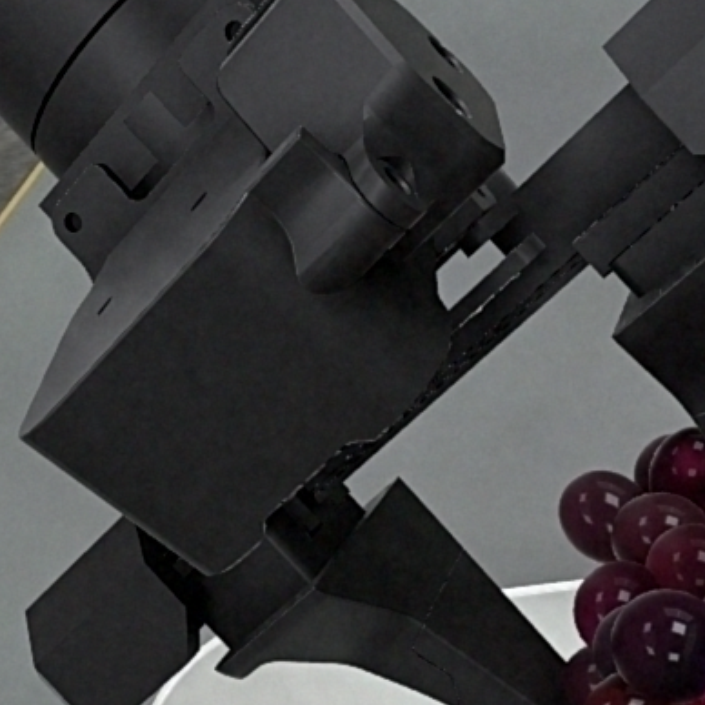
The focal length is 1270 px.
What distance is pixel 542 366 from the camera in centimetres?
53.7

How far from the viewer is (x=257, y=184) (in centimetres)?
14.1

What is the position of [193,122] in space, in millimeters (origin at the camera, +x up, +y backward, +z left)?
(35, -198, 24)

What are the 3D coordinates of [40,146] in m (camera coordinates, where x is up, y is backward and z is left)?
(0.034, -0.215, 0.052)

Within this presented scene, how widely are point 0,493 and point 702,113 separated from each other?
453mm

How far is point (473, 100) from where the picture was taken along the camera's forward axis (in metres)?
0.156

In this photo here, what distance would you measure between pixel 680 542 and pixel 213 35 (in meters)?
0.118

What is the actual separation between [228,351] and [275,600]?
0.285 ft

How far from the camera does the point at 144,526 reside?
0.527 ft

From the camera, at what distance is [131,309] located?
15.1cm

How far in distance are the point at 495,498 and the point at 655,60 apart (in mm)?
330

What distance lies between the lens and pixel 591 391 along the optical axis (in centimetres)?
52.0

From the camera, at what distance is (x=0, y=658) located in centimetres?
50.0

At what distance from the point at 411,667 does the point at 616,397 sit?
1.006 feet

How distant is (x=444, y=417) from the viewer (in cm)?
53.1

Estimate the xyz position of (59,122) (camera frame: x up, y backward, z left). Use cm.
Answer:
(3.7, -20.7, 4.7)

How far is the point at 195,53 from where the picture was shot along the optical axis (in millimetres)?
192
